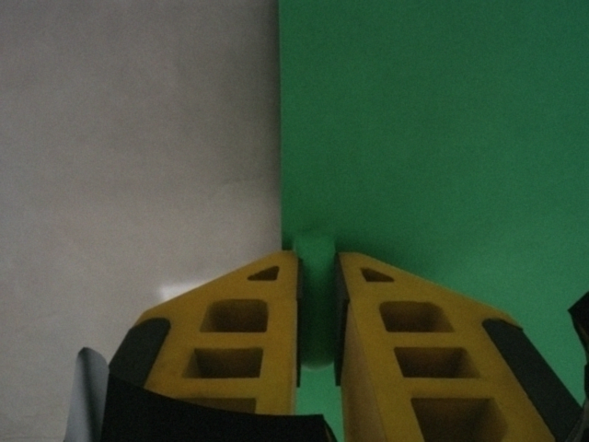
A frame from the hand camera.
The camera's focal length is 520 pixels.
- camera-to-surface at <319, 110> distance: 101 mm
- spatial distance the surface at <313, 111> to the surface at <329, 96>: 4 mm
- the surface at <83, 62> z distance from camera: 119 mm
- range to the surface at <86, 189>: 133 mm
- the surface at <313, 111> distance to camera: 101 mm
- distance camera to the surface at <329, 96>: 100 mm
